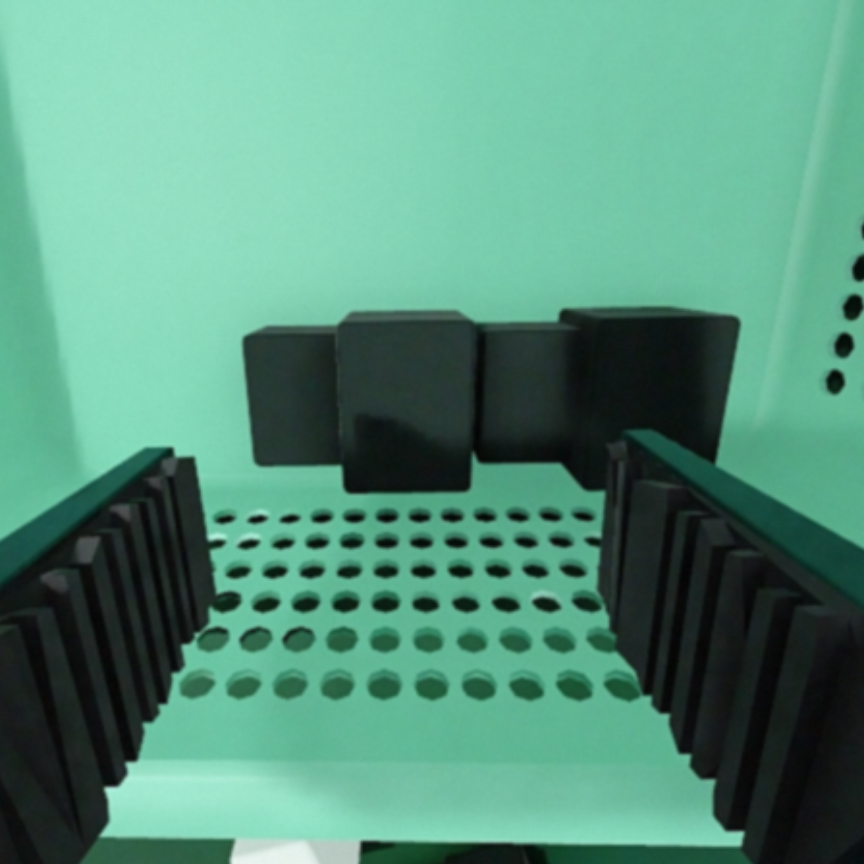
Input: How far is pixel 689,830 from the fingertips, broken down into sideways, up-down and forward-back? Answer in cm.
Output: Right by 5.5 centimeters / down by 6.6 centimeters / forward by 0.5 centimeters.
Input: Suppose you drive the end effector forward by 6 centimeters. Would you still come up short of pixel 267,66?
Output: Yes.
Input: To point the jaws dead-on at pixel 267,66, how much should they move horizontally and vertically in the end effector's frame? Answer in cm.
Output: Left by 3.6 centimeters / up by 8.6 centimeters.
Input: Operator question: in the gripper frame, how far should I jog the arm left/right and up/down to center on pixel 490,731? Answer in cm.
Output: Right by 1.9 centimeters / down by 5.3 centimeters.
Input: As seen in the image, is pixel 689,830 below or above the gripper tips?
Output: Below.
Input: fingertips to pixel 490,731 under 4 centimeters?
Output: No.
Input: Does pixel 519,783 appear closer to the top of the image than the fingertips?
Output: No.
